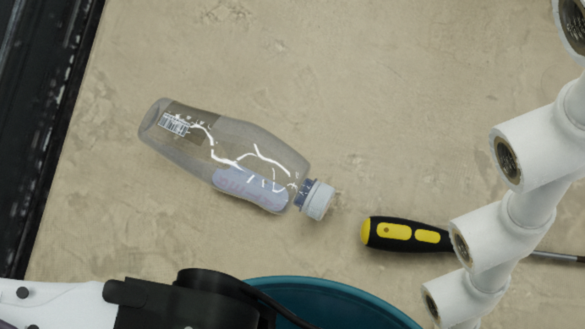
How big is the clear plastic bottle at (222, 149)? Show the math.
Real size ~ 16.3 cm
Edge pixels: (147, 112), (313, 195)
Size in the image = sqrt((313 - 147)**2 + (195 - 112)**2) = 186 px
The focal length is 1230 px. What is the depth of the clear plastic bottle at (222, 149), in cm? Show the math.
Distance from the camera = focal length * real size / size in the image = 1230 * 16.3 / 186 = 107.8 cm
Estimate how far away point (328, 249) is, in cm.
108.2
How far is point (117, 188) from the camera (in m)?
1.095
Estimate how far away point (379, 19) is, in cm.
114.5
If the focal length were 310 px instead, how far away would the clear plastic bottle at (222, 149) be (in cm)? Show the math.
Distance from the camera = focal length * real size / size in the image = 310 * 16.3 / 186 = 27.2 cm
